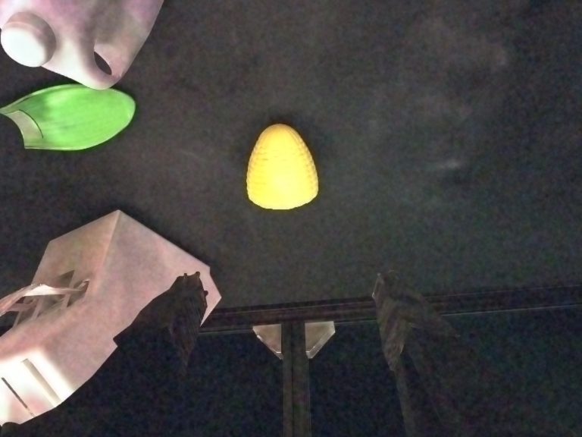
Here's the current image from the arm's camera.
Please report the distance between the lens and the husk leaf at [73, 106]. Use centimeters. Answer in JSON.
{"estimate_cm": 20.7}
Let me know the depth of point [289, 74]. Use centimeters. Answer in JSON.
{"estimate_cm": 19.6}
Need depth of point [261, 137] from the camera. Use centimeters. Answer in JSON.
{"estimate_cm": 20.9}
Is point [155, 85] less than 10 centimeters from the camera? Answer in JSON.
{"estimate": false}
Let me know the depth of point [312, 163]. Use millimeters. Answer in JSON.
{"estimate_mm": 217}
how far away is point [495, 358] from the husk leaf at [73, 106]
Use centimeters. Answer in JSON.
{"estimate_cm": 36.9}
